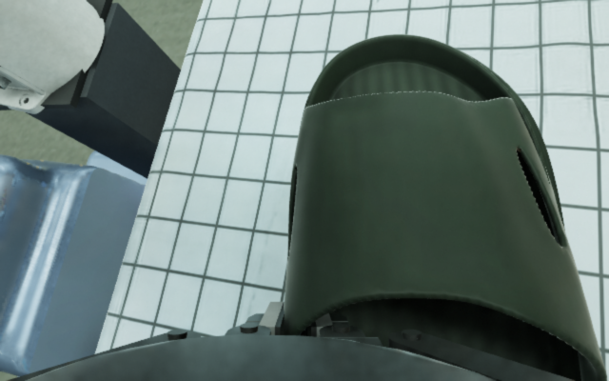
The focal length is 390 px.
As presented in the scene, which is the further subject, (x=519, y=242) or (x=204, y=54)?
(x=204, y=54)

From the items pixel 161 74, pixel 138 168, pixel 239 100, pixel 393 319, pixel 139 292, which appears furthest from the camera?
pixel 138 168

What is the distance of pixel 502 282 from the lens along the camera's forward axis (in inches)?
4.21

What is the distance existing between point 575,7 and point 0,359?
679 millimetres

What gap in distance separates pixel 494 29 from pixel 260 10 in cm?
24.2

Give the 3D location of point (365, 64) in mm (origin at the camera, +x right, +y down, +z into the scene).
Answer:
(31, -64, 201)

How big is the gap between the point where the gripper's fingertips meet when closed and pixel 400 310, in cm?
4.5

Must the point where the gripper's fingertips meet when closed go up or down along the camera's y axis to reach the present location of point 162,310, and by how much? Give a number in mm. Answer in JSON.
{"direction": "down", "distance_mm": 55}

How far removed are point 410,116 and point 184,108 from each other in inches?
12.91

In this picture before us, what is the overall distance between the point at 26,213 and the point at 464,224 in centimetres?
50.7

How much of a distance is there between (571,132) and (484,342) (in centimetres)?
23.6

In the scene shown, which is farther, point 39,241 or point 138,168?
point 138,168

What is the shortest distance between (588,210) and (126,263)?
0.394 meters

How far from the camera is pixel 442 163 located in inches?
5.18

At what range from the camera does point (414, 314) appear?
0.159m

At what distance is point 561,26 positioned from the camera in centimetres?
33.7

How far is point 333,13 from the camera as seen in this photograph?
407 millimetres

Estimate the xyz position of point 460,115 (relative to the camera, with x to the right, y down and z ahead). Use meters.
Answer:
(0.058, -0.028, 0.146)

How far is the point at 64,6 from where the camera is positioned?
451 millimetres

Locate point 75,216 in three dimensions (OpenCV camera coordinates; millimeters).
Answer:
(-285, 33, 491)

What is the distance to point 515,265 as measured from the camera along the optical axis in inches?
4.39

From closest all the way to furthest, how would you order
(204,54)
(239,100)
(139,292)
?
(139,292), (239,100), (204,54)

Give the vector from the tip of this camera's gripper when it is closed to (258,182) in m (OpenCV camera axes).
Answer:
(-0.041, -0.060, 0.224)

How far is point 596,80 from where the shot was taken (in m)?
0.316

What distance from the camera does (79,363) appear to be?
23mm

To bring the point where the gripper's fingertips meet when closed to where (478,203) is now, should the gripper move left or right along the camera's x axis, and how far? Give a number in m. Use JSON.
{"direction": "right", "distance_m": 0.057}
